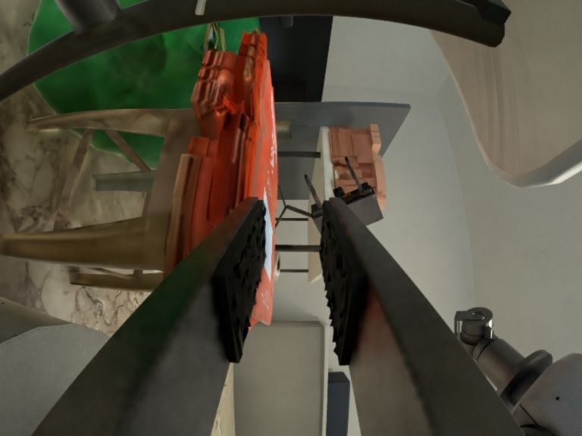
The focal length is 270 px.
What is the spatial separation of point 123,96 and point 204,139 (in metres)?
0.277

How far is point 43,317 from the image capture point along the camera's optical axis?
228mm

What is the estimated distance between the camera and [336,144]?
1.093 metres

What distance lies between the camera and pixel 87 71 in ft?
1.067

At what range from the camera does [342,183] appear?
1.028 m

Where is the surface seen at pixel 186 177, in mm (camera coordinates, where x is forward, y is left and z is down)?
(274, 114, -44)

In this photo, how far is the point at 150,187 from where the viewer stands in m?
0.600

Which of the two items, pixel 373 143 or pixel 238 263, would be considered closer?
pixel 238 263

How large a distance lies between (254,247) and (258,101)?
0.289 metres

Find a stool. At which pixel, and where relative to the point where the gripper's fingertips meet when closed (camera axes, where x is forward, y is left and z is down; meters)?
(145,251), offset (0.182, 0.170, 0.035)

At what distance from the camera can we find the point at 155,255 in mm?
276

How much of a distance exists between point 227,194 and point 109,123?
28.7cm

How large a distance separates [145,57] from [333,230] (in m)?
0.532

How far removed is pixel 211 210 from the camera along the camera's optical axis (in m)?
0.252

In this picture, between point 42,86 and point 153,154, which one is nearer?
point 42,86

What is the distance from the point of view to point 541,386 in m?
0.232

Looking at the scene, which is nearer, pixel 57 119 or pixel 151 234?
pixel 151 234

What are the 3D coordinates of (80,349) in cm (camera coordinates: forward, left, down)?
(24.9, 28.4, 17.8)
